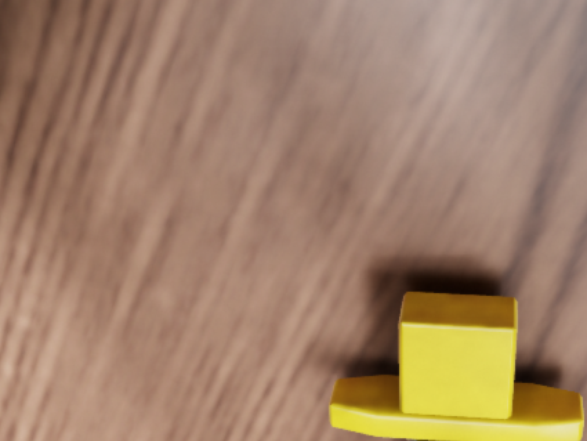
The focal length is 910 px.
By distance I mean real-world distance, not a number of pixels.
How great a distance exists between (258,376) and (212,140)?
51mm

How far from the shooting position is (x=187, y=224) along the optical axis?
16.8 cm

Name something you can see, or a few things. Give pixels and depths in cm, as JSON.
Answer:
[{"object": "yellow knob", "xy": [463, 402], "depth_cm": 15.8}]

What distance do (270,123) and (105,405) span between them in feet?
0.248

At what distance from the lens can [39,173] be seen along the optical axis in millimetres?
169

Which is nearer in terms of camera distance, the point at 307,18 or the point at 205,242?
the point at 307,18

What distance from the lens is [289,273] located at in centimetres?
16.9

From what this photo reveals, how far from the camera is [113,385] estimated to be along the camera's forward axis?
0.192 m

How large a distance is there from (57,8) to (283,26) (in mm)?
36

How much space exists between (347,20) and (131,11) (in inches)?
1.36

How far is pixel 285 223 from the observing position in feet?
0.538

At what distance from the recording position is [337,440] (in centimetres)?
18.8

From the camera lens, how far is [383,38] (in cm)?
14.3

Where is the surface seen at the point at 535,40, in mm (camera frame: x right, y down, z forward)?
(37, -28, 137)

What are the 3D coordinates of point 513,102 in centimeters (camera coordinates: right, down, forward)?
(3.5, -1.9, 14.3)

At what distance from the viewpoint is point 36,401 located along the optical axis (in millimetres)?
198
